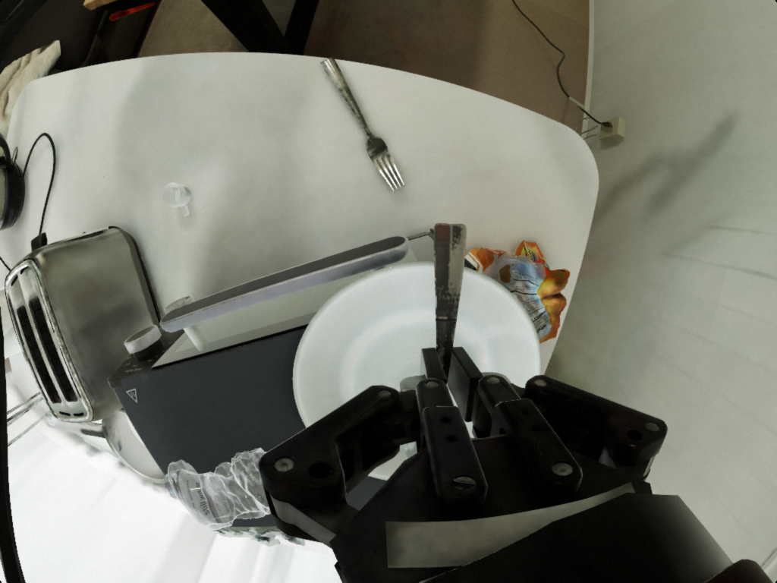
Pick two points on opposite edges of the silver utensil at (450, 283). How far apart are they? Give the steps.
True span ≈ 6.7 cm
Opposite edges: (450, 223), (450, 362)
Span in the image = 362 - 223 = 139 px
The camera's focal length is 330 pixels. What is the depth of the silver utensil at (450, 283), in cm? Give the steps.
Depth = focal length * true span / span in the image = 330 * 6.7 / 139 = 15.9 cm
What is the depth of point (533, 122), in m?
0.39
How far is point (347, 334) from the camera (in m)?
0.22
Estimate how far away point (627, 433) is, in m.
0.08
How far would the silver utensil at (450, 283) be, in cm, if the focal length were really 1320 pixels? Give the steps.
Depth = focal length * true span / span in the image = 1320 * 6.7 / 139 = 63.6 cm
